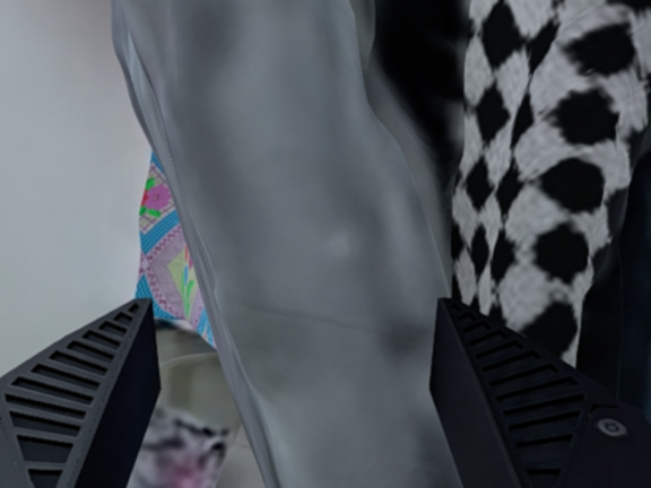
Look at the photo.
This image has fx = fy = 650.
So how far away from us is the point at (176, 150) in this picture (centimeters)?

14.2 cm

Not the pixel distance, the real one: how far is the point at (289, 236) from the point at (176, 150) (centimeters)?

3.2 cm

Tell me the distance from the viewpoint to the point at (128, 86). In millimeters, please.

293 mm

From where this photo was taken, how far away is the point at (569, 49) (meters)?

0.173 m

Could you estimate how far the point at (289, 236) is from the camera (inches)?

6.0 in

